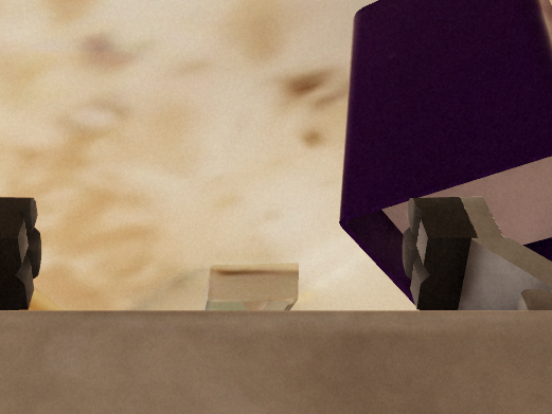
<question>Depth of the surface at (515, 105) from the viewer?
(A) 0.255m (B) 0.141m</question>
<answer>A</answer>
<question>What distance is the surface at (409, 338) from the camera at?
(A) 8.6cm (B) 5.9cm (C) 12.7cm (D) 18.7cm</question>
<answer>C</answer>
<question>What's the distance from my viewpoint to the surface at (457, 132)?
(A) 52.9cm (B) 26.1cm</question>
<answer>B</answer>
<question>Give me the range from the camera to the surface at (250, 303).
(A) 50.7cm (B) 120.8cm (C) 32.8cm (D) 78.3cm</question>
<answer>A</answer>
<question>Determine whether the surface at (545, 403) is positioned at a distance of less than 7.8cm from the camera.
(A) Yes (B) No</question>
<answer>B</answer>
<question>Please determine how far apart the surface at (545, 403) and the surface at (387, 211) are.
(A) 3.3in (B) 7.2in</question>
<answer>B</answer>
